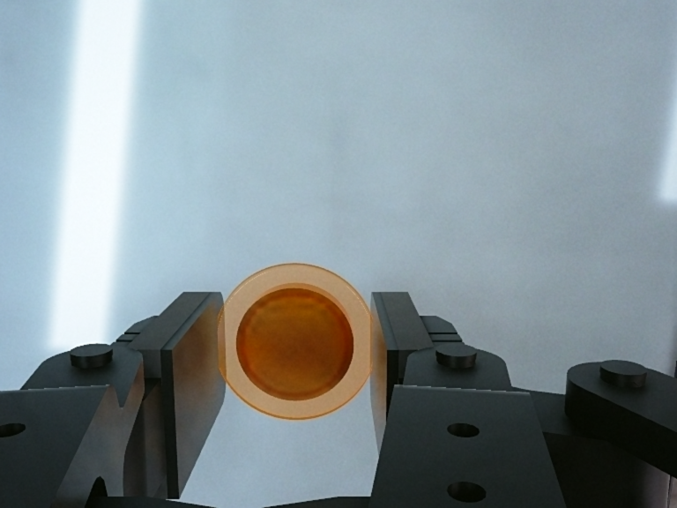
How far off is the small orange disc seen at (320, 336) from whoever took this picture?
0.119 m

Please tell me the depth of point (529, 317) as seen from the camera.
0.185 m

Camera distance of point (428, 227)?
0.181 m

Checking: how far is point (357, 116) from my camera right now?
0.176 m

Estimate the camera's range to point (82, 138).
0.178 m

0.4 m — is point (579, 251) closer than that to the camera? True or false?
true

